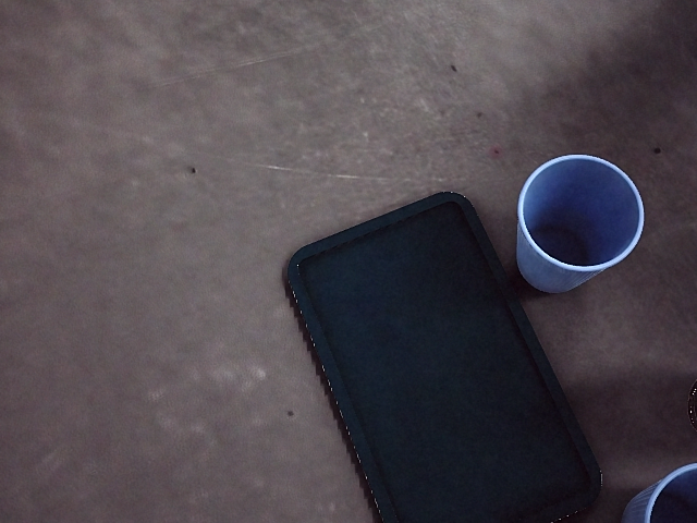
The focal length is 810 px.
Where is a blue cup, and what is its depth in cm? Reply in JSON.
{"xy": [567, 198], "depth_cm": 61.0}
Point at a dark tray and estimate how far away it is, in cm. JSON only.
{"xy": [375, 292], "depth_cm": 64.5}
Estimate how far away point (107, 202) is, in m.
0.689
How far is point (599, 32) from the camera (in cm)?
70.6
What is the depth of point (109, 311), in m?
0.660
